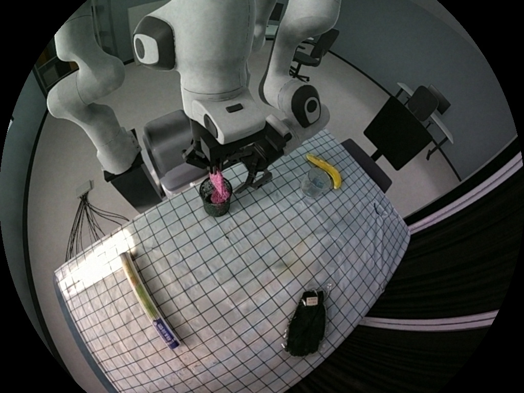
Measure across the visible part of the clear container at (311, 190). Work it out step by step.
Actual size ~ 7.7 cm
Edge pixels: (302, 180), (317, 196)
Size in pixels = sqrt((317 - 302)**2 + (196 - 180)**2) = 22 px
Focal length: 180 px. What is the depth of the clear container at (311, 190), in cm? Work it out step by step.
Depth = focal length * actual size / size in pixels = 180 * 7.7 / 22 = 63.0 cm
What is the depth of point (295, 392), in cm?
34.4
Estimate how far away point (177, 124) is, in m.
0.644
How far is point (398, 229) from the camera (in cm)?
66.8
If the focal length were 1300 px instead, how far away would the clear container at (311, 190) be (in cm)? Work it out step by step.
Depth = focal length * actual size / size in pixels = 1300 * 7.7 / 22 = 455.0 cm
